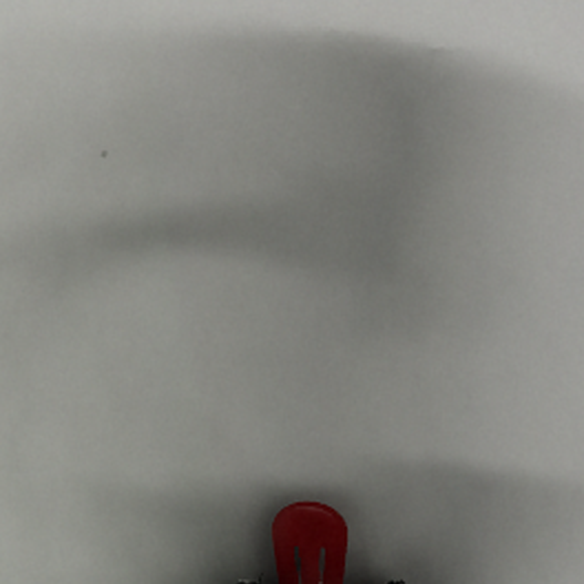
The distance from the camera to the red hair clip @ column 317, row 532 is 8 cm.
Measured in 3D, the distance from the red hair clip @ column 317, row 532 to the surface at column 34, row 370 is 6 cm.
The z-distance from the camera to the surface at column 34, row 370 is 8 cm.
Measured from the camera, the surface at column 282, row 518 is 8 cm away.
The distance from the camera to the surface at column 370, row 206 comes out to 7 cm.
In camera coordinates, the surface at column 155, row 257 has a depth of 7 cm.
